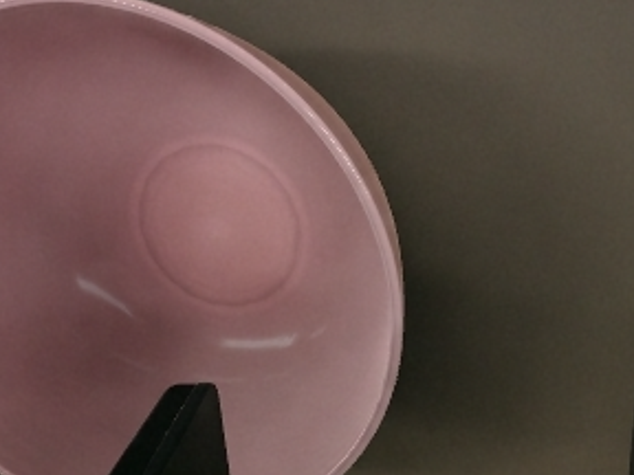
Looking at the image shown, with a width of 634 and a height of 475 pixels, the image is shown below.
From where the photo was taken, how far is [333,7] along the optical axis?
0.186 m

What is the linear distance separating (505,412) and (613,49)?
4.02 inches

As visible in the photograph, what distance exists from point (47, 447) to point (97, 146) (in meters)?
0.076

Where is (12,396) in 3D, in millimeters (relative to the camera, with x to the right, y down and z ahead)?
(-74, 40, 200)

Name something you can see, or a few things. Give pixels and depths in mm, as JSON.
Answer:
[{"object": "pink bowl", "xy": [113, 273], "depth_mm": 219}]

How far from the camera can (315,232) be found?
198mm

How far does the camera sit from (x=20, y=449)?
0.633 feet

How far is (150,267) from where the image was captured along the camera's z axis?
0.714 ft

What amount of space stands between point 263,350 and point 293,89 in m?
0.095

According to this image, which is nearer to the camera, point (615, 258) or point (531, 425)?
point (615, 258)

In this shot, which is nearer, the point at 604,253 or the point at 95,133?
the point at 604,253

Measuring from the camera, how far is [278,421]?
198 mm

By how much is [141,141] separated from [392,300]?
92 mm

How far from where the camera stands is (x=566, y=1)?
0.168m

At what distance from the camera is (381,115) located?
19.0 cm

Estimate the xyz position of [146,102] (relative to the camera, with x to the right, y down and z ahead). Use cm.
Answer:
(-4.0, -3.3, 19.8)

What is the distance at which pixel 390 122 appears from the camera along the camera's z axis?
0.190 metres
